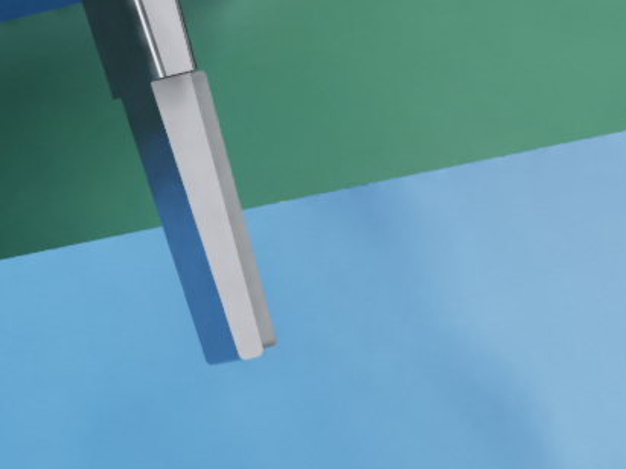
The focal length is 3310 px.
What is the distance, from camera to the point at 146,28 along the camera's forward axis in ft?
1.810

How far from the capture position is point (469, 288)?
670 mm

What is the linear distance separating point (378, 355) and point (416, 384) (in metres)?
0.010

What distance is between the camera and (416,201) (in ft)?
2.245

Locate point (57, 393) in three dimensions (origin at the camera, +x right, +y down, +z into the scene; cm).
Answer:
(-5.0, 3.1, 64.8)

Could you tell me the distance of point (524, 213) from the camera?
683 mm

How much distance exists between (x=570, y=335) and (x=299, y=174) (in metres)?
1.045

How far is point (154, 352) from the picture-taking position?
0.655m

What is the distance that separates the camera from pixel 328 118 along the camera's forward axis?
1.732 metres

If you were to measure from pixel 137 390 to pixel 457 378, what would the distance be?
0.063 meters

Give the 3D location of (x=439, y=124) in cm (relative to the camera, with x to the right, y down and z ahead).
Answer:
(6.6, -5.8, 173.2)

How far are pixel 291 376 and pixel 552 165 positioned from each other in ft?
0.261

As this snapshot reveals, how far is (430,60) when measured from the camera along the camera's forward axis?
1.762 metres

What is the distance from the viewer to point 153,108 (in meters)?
0.560

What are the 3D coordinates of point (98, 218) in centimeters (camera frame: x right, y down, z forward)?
(-10.9, -0.8, 168.0)

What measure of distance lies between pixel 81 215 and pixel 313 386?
1.036m

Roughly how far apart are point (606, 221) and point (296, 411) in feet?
0.270

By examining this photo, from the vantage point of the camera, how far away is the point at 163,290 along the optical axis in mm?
666
